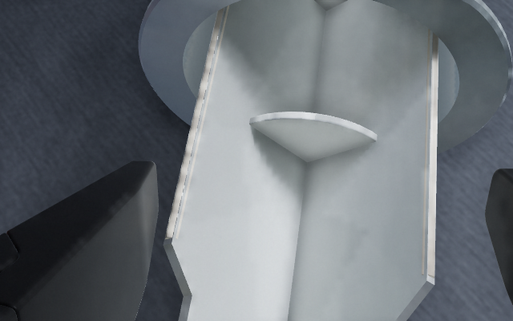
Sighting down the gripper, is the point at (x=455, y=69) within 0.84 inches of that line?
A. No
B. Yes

A

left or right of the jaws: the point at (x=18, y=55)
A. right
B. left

B

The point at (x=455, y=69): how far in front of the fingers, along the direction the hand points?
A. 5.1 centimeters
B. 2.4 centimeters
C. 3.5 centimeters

A

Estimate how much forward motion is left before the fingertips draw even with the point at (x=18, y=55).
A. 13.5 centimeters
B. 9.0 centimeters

B

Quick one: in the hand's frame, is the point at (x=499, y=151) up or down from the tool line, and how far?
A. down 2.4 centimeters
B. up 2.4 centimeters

A

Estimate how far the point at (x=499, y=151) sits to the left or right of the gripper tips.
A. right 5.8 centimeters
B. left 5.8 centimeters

A

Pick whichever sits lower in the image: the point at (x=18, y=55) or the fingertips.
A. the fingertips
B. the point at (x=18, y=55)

A

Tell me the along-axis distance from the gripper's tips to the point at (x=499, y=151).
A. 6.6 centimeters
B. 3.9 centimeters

A

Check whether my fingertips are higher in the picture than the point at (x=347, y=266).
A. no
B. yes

B

